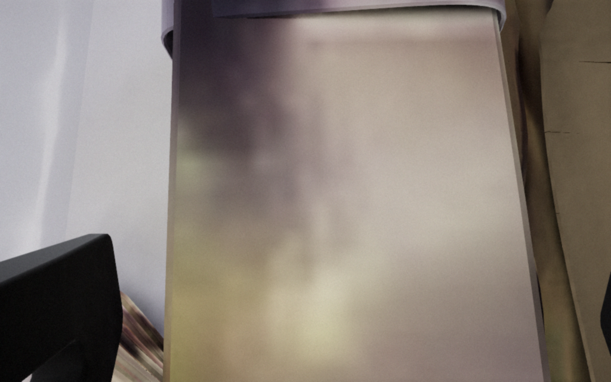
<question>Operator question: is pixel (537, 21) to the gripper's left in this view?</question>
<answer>No.</answer>
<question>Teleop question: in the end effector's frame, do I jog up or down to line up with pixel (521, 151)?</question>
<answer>Shift down.</answer>
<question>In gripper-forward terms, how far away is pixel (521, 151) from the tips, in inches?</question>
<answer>Approx. 7.1 in.</answer>
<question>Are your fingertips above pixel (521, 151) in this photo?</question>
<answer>No.</answer>
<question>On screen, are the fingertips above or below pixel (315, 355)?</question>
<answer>In the frame, the fingertips are above pixel (315, 355).</answer>
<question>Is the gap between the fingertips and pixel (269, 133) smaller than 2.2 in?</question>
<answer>Yes.</answer>
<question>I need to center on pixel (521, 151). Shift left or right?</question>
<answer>Pretty sure it's right.</answer>
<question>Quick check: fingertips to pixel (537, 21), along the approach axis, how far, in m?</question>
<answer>Pixel (537, 21) is 0.233 m ahead.</answer>
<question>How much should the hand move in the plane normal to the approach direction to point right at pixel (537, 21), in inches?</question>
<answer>Go 3.9 in right and 0.6 in down.</answer>
